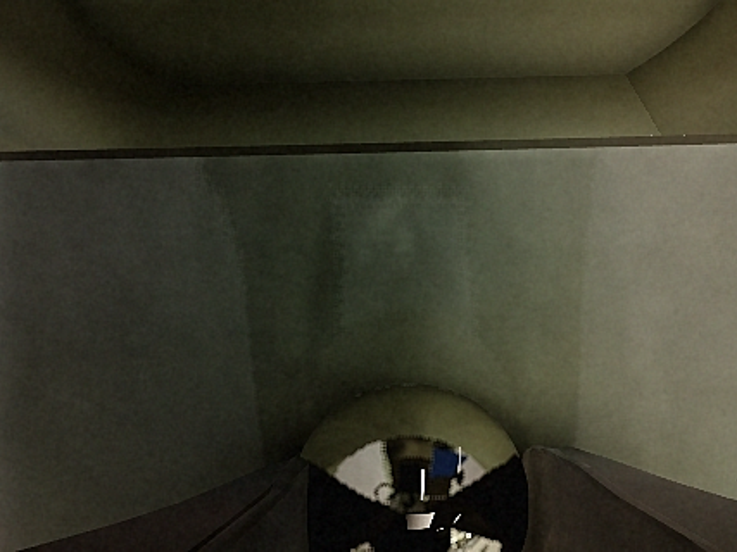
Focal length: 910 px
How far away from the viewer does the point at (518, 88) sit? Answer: About 23.6 cm
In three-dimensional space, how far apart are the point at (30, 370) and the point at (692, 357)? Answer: About 6.5 cm
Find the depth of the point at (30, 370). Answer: About 8.9 cm
